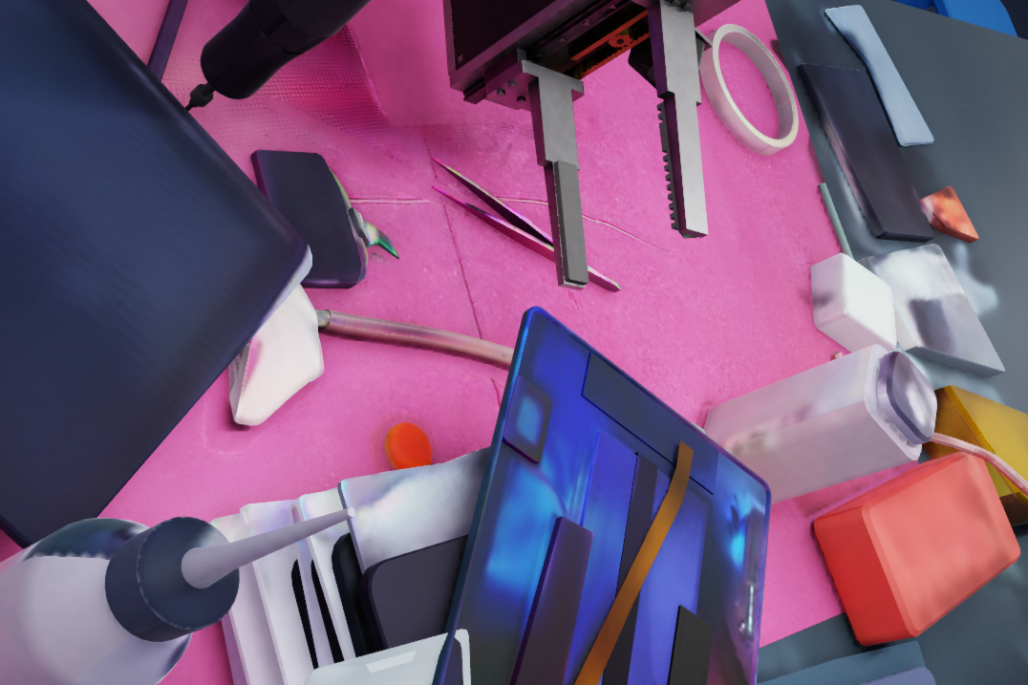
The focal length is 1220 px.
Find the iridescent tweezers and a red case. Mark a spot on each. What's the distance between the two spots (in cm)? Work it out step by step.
Iridescent tweezers: at (521, 224), depth: about 62.9 cm
Red case: at (890, 588), depth: about 69.1 cm
Offset across the image: about 29.1 cm
Depth offset = 69.1 - 62.9 = 6.2 cm
Total distance = sqrt(offset across the image^2 + depth offset^2) = sqrt(29.1^2 + 6.2^2) = 29.8 cm
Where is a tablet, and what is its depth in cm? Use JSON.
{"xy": [589, 492], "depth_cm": 47.6}
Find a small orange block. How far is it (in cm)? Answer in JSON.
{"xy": [936, 207], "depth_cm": 98.5}
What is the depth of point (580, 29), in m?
0.512
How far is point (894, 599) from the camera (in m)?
0.690
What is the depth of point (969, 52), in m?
1.185
